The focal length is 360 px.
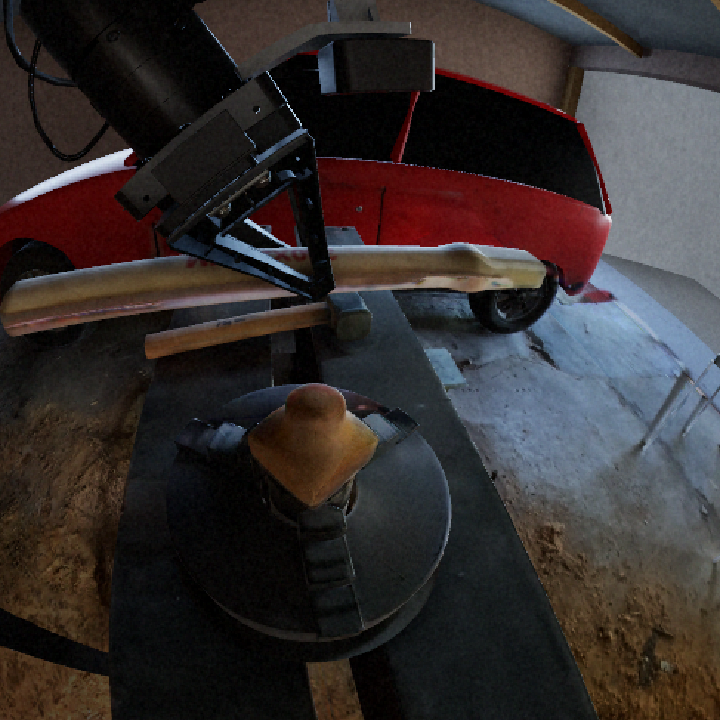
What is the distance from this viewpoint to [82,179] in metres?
1.055

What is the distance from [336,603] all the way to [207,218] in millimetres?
184

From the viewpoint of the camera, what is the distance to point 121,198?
92 millimetres

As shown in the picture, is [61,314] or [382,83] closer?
[382,83]

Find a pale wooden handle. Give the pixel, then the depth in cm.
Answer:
[148, 294], 14.8 cm

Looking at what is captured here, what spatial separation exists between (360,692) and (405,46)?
1.833ft

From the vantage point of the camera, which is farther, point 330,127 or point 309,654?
point 330,127

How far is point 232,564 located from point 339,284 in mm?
159

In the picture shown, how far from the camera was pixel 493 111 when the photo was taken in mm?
1331

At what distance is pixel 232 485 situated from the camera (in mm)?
201

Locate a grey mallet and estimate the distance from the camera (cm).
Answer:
[345,314], 43.3 cm

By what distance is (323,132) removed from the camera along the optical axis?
1241 mm

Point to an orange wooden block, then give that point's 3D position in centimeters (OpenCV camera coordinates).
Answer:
(320, 466), at (-1.9, 4.9, 16.2)

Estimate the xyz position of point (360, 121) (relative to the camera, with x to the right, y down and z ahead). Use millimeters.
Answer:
(-4, -965, 1250)

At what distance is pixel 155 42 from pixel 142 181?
0.056m

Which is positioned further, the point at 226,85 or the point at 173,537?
the point at 173,537

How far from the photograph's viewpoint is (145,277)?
0.148 metres

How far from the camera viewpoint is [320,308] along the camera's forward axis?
0.458 meters

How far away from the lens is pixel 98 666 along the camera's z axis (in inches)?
11.62

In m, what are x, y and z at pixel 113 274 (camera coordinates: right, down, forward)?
(-0.120, -0.042, 0.145)
